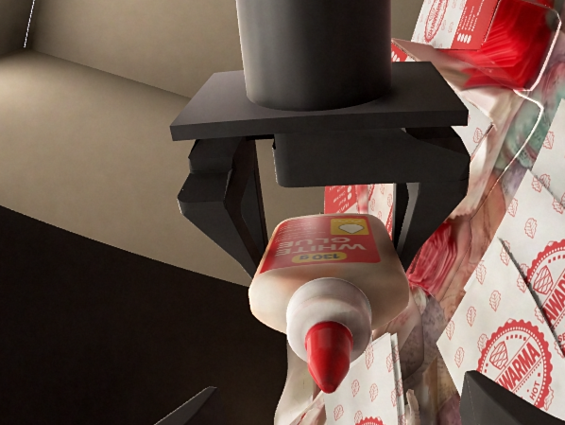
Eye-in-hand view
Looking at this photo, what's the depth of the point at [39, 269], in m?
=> I'd say 0.890 meters.
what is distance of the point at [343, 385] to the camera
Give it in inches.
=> Estimated at 16.3 inches.
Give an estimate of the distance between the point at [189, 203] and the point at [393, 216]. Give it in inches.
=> My estimate is 4.1 inches.
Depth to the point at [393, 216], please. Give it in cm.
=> Around 21.7 centimeters.
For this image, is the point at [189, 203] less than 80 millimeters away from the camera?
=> no
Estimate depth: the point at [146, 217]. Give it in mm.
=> Depth: 1356 millimeters.
